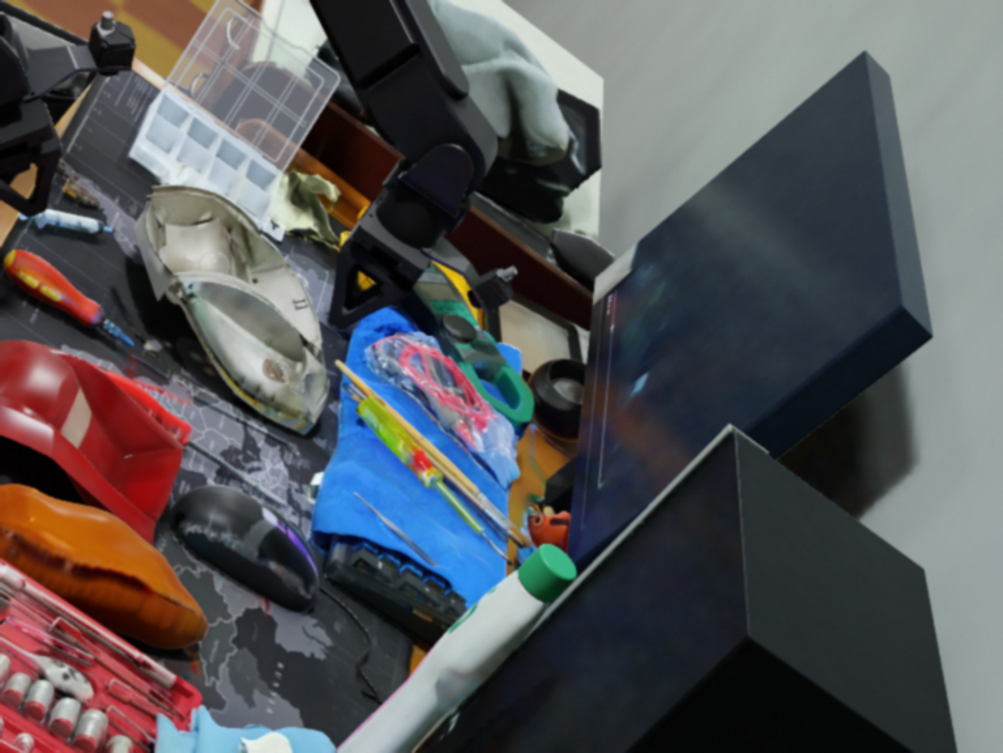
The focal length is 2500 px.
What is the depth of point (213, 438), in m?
1.861
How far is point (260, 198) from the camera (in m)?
2.159
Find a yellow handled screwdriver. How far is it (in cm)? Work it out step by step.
Location: (396, 442)
Edge pixels: (362, 401), (511, 565)
Size in pixels = sqrt((511 - 362)^2 + (565 - 401)^2) = 222 px
Physical size ≈ 17.7 cm
Depth = focal length * physical size / size in pixels = 2500 * 17.7 / 222 = 199.3 cm
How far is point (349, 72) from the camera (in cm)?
203.6
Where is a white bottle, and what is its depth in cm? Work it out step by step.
Location: (550, 565)
Edge pixels: (438, 640), (481, 683)
Size in pixels = sqrt((481 - 438)^2 + (683 - 640)^2) = 61 px
Physical size ≈ 3.8 cm
Depth = focal length * physical size / size in pixels = 2500 * 3.8 / 61 = 155.7 cm
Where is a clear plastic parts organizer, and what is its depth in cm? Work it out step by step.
Location: (268, 94)
Edge pixels: (169, 74), (301, 143)
Size in pixels = sqrt((301 - 169)^2 + (143 - 74)^2) = 149 px
Physical size ≈ 13.2 cm
Depth = focal length * physical size / size in pixels = 2500 * 13.2 / 149 = 221.5 cm
